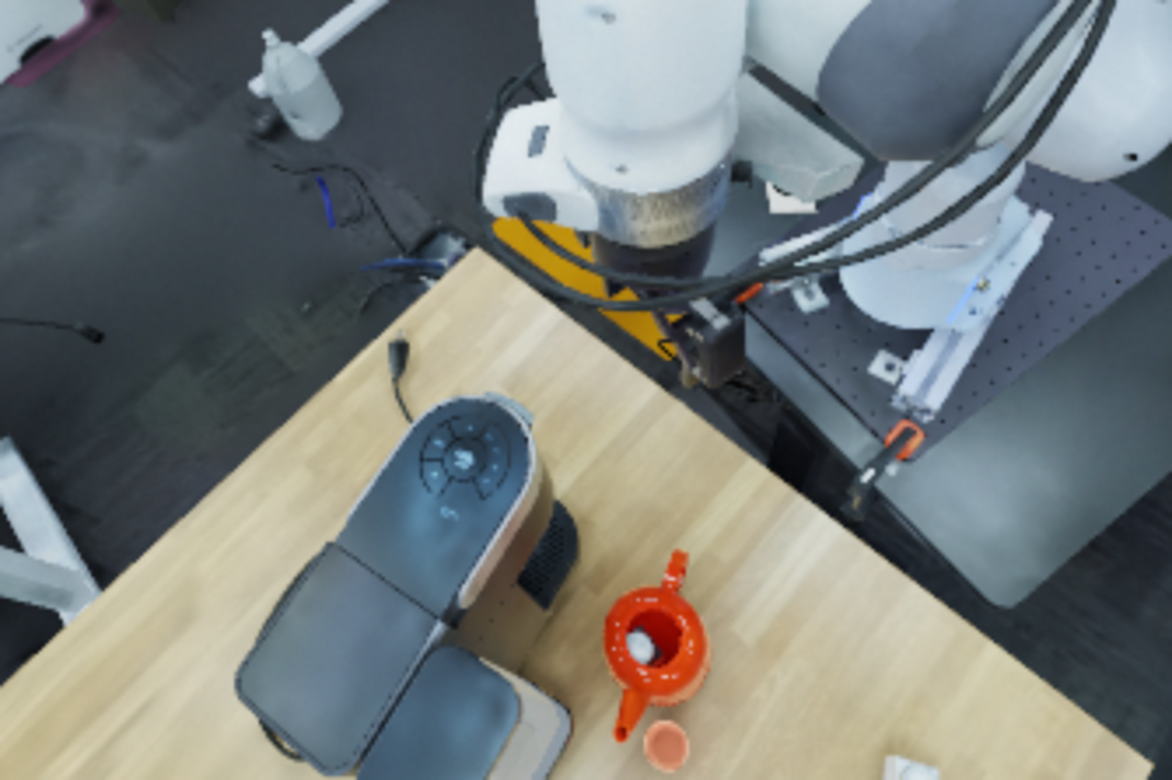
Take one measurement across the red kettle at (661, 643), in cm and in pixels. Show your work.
Physical span ≈ 10.1 cm
Endpoints: (605, 650), (709, 638)
Span in the image = √((709 - 605)² + (650 - 638)²) = 105 px
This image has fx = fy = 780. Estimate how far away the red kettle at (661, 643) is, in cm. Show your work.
Distance from the camera = focal length × physical span / span in the image = 780 × 10.1 / 105 = 75.0 cm
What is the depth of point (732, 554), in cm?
85.6
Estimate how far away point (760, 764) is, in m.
0.754
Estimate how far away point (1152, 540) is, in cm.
142.6
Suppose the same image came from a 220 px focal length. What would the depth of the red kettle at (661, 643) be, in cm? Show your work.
Distance from the camera = focal length × physical span / span in the image = 220 × 10.1 / 105 = 21.2 cm
